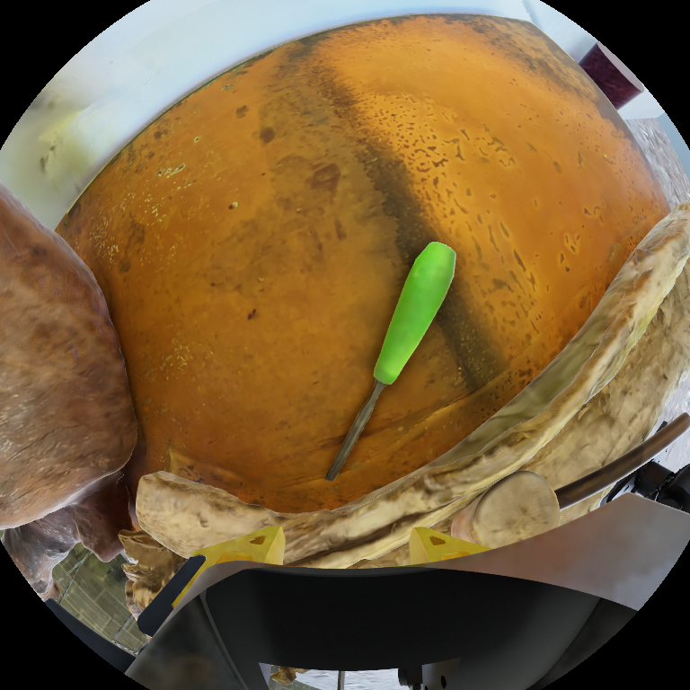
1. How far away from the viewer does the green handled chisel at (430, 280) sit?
7.8 in
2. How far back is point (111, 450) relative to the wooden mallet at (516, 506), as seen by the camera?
3.2 in
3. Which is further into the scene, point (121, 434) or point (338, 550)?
point (121, 434)
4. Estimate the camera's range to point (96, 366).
8.0 in
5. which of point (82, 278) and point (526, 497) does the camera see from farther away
point (82, 278)
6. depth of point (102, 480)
8.3 in
